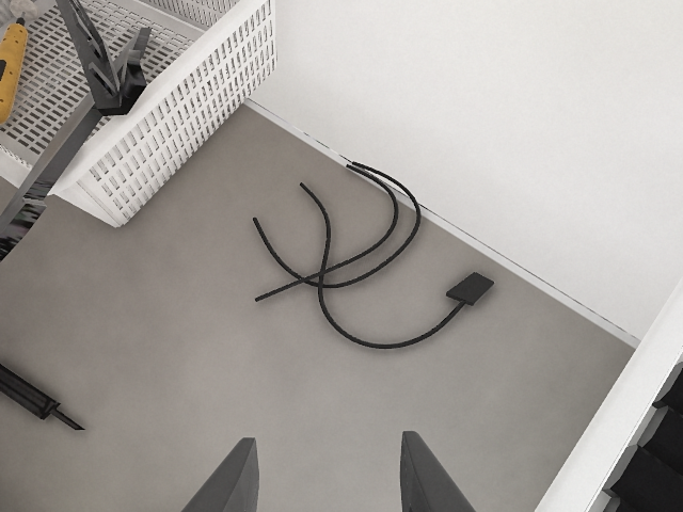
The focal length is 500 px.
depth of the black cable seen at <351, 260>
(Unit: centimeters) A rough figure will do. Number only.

41

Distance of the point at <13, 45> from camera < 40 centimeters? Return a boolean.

False

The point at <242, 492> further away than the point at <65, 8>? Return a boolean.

False

